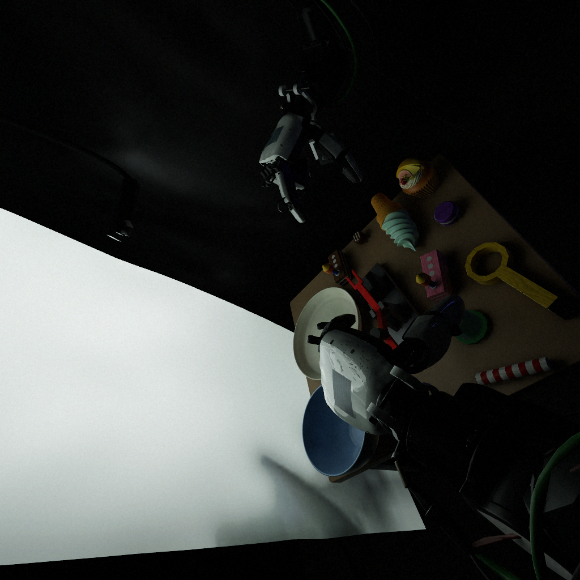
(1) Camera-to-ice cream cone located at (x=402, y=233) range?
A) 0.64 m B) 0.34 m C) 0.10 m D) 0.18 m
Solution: A
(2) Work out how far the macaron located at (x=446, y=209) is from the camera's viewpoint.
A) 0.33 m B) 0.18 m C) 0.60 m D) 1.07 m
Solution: C
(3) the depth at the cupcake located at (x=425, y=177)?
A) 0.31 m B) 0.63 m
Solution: B
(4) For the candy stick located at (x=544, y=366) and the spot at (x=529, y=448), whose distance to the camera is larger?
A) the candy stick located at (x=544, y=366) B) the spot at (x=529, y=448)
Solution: A
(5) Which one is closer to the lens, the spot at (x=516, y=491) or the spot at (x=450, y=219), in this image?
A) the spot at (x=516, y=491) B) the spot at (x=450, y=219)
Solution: A
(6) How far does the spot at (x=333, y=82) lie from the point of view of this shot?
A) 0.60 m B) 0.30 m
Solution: A
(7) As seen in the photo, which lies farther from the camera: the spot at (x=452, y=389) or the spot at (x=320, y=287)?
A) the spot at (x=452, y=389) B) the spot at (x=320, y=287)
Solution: B
